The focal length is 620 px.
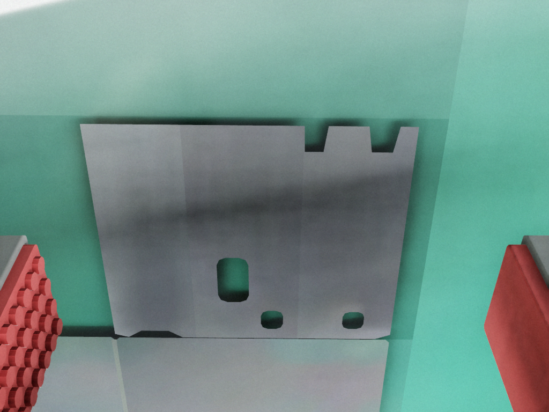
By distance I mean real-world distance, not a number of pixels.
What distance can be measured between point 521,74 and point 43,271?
0.10 meters

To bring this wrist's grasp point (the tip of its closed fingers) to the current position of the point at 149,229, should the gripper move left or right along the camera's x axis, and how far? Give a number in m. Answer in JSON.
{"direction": "left", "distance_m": 0.029}

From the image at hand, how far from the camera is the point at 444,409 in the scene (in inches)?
7.09

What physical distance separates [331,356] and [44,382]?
7.8 cm

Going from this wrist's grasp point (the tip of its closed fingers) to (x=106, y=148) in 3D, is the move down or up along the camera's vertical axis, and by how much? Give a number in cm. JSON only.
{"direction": "up", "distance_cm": 2.0}

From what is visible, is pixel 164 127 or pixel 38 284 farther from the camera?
pixel 164 127

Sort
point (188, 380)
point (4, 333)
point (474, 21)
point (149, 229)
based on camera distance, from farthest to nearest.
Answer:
1. point (188, 380)
2. point (149, 229)
3. point (474, 21)
4. point (4, 333)

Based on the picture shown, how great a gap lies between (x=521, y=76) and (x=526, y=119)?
10 millimetres

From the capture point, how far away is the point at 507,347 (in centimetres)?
10.8

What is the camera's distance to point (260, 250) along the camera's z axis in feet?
0.48

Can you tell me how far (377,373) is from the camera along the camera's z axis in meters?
0.17

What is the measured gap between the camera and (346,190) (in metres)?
0.14

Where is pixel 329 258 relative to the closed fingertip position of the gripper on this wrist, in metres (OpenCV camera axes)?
(0.013, 0.004, 0.024)

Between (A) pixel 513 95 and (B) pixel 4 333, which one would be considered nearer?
(B) pixel 4 333

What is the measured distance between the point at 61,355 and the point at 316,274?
0.234ft

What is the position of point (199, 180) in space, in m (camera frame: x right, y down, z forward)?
(-0.017, -0.006, 0.137)

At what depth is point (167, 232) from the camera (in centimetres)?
14.4

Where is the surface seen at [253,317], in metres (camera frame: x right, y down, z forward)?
(-0.005, 0.028, 0.157)

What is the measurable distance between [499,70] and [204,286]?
8.3 centimetres

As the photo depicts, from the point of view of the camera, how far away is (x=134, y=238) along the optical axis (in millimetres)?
145

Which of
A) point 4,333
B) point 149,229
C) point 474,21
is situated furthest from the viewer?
point 149,229

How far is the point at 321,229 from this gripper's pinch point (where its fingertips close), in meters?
0.02

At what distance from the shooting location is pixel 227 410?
0.574 feet

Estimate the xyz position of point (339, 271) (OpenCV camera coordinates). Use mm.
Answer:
(16, 16, 149)

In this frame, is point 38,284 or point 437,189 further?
point 437,189

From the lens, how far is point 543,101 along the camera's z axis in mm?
131
